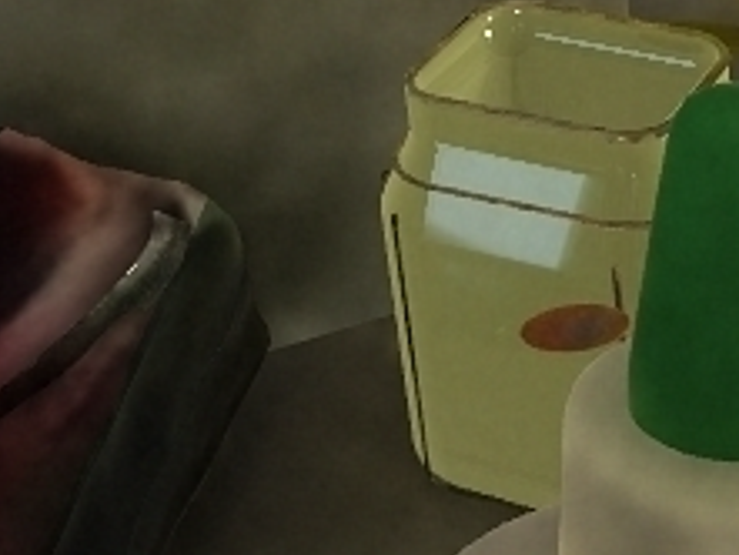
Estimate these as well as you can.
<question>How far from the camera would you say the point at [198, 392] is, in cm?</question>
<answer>Somewhere near 31.4 cm.</answer>
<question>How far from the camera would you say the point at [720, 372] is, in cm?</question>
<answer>Somewhere near 12.0 cm.</answer>
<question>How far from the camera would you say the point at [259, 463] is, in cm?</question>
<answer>Somewhere near 34.9 cm.</answer>
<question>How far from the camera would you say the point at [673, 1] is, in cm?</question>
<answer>Somewhere near 34.6 cm.</answer>
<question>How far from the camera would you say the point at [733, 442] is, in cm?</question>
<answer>Somewhere near 12.2 cm.</answer>
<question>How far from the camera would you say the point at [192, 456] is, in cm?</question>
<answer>Somewhere near 32.0 cm.</answer>
